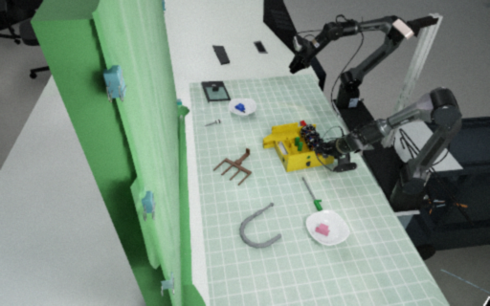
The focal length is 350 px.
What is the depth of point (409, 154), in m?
1.416
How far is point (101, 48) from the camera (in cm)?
38.0
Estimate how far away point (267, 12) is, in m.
2.470
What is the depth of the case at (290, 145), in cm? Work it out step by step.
True size ~ 23.3 cm
Edge pixels: (271, 126), (312, 167)
Apparent size = sqrt((312 - 271)**2 + (167 - 126)**2) = 58 px
Depth = focal length * true size / apparent size = 350 * 23.3 / 58 = 140.6 cm
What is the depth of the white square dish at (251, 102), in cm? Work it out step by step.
True size ~ 12.5 cm
Edge pixels: (228, 107), (256, 107)
Apparent size = 256 - 228 = 28 px
Depth = focal length * true size / apparent size = 350 * 12.5 / 28 = 156.2 cm
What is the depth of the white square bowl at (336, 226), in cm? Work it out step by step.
True size ~ 11.6 cm
Edge pixels: (319, 211), (335, 243)
Apparent size = sqrt((335 - 319)**2 + (243 - 211)**2) = 36 px
Depth = focal length * true size / apparent size = 350 * 11.6 / 36 = 112.8 cm
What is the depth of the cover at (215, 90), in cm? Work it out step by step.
True size ~ 11.6 cm
Edge pixels: (204, 92), (226, 89)
Apparent size = sqrt((226 - 204)**2 + (92 - 89)**2) = 22 px
Depth = focal length * true size / apparent size = 350 * 11.6 / 22 = 184.5 cm
